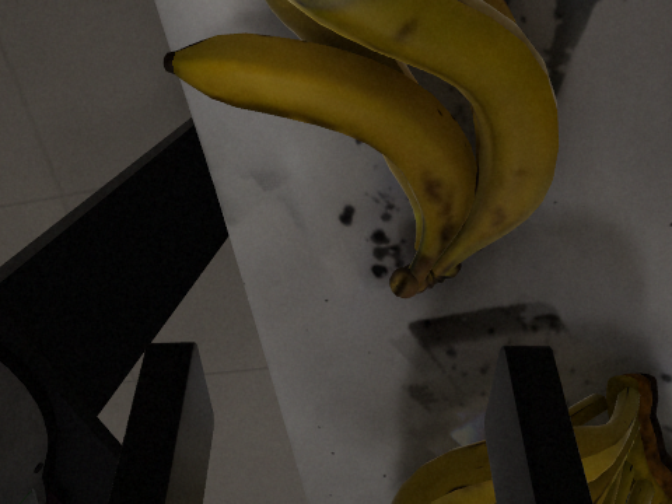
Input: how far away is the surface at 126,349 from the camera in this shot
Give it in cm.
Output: roughly 65.3 centimetres
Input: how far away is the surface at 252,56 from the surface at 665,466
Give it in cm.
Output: roughly 31.9 centimetres
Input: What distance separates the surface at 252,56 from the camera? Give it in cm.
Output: roughly 31.2 centimetres
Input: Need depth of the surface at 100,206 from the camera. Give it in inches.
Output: roughly 27.9 inches
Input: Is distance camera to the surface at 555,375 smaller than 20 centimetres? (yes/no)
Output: yes
